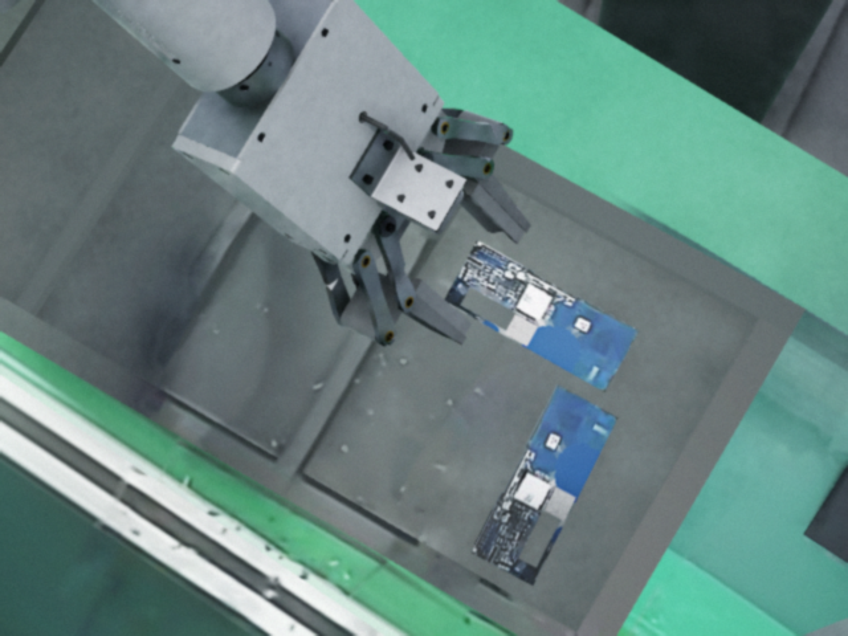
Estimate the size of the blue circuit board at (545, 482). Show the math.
Physical size ≈ 9.8 cm
Edge pixels: (501, 569), (587, 400)
Apparent size = √((587 - 501)² + (569 - 400)²) = 190 px
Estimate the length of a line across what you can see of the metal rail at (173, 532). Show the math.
Physical size ≈ 3.8 cm
Edge pixels: (151, 565), (192, 504)
Apparent size = √((192 - 151)² + (565 - 504)²) = 73 px
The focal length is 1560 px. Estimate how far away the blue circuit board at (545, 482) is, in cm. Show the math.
Depth = focal length · physical size / apparent size = 1560 · 9.8 / 190 = 80.5 cm
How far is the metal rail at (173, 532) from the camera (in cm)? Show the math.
Depth = focal length · physical size / apparent size = 1560 · 3.8 / 73 = 81.2 cm
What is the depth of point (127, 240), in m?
0.84
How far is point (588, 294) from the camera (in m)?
0.83
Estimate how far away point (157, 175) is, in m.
0.85
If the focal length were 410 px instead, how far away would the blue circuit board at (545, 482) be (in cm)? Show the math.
Depth = focal length · physical size / apparent size = 410 · 9.8 / 190 = 21.1 cm
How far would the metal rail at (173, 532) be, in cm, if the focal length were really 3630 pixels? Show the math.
Depth = focal length · physical size / apparent size = 3630 · 3.8 / 73 = 189.0 cm
